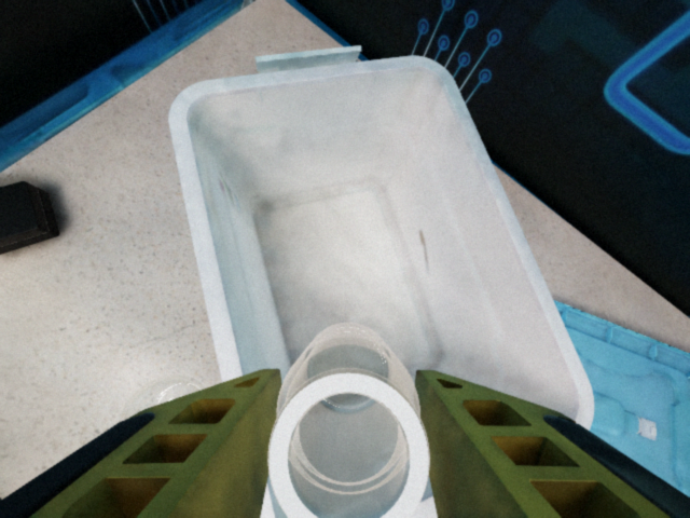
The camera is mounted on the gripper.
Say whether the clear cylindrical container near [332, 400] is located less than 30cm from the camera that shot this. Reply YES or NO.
YES
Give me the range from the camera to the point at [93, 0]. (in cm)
about 33.4cm
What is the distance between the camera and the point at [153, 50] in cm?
about 42.4cm
